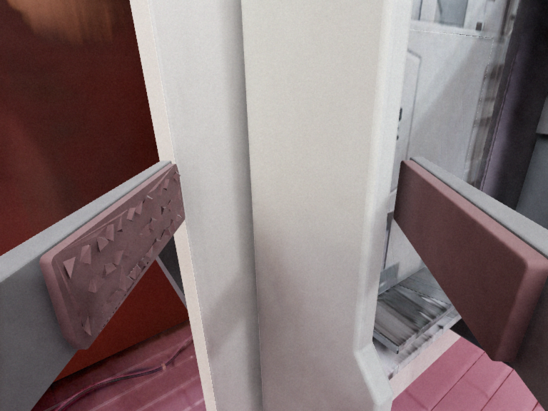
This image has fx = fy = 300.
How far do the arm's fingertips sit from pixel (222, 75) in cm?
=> 6 cm.
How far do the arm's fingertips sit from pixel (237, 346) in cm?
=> 11 cm.
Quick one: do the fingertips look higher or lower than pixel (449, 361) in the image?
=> Higher.
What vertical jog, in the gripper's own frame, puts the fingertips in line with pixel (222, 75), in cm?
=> 3 cm up.
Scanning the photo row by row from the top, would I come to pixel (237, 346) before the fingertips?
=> No.
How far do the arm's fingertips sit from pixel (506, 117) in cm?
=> 25 cm.
